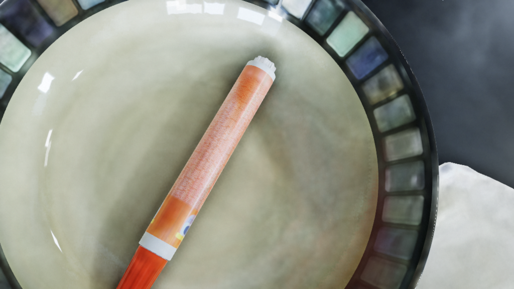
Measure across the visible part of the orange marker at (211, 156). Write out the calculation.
True size ~ 1.6 cm
Opposite edges: (196, 147), (225, 165)
Size in the image = sqrt((225 - 196)**2 + (165 - 147)**2) = 34 px
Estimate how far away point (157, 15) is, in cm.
23.0
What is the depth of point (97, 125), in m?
0.231
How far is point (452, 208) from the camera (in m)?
0.252
